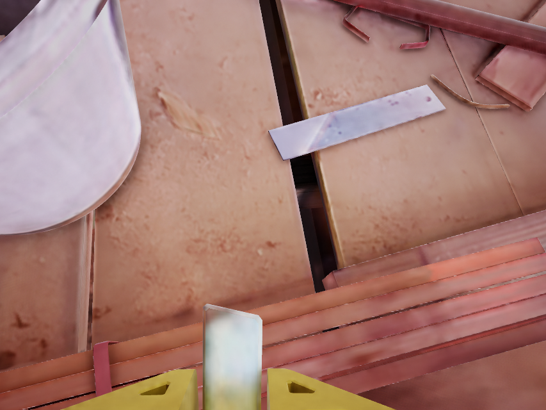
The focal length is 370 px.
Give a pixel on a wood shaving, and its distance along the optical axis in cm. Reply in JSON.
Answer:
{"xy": [499, 106], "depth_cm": 42.9}

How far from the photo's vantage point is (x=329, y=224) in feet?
1.214

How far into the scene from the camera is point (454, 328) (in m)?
0.212

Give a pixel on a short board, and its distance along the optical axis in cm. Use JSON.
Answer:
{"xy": [514, 66], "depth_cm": 45.0}

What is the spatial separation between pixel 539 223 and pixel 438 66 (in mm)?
216

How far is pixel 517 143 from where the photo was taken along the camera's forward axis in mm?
417

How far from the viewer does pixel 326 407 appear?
0.062 m

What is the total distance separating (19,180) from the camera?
211 mm

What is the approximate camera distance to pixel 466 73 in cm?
45.0

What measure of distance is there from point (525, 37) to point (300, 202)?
0.326 m

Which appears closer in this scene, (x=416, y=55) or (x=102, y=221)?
(x=102, y=221)

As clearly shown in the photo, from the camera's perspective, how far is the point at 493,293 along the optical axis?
0.724ft

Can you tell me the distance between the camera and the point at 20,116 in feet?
0.565

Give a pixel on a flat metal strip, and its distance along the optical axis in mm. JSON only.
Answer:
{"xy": [287, 141], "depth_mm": 382}

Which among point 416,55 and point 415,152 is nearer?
point 415,152

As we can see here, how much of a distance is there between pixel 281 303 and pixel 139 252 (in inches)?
6.62

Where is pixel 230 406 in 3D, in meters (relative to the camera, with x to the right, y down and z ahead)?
(-0.009, 0.042, 0.077)

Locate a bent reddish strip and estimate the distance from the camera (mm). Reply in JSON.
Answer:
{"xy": [427, 36], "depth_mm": 457}

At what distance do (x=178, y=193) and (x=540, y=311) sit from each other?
0.286 meters

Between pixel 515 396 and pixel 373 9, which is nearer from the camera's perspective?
pixel 515 396

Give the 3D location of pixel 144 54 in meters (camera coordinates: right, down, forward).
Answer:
(-0.146, -0.170, 0.410)
